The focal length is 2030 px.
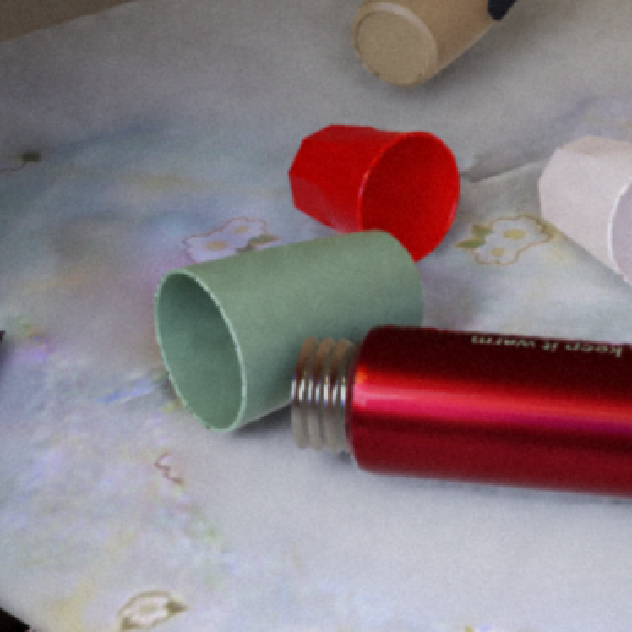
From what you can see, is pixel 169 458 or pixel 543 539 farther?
pixel 169 458

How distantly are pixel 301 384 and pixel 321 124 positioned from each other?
0.312m

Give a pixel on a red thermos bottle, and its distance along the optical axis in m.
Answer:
(524, 386), 0.788 m

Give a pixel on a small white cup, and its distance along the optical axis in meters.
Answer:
(621, 217), 0.982 meters

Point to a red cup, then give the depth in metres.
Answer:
[326, 176], 0.965 metres

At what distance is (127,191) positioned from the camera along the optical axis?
1058 mm

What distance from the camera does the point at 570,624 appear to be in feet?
2.483

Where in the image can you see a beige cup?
(403, 7)

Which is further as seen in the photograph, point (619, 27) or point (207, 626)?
point (619, 27)

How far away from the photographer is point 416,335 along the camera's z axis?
2.672 ft

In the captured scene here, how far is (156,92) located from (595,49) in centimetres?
25.0

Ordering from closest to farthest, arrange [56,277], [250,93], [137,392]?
[137,392] < [56,277] < [250,93]

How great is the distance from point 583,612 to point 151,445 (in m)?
0.211

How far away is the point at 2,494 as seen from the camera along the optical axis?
85.3 cm

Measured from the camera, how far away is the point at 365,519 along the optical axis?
818 mm

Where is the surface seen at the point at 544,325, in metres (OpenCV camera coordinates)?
(0.104, 0.004, 0.922)

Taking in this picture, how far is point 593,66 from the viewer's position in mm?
1131

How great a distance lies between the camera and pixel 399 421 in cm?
79.9

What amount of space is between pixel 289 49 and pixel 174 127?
0.106m

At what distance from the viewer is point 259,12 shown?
1.228 metres

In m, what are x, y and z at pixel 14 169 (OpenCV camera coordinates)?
(-0.162, -0.078, 1.089)
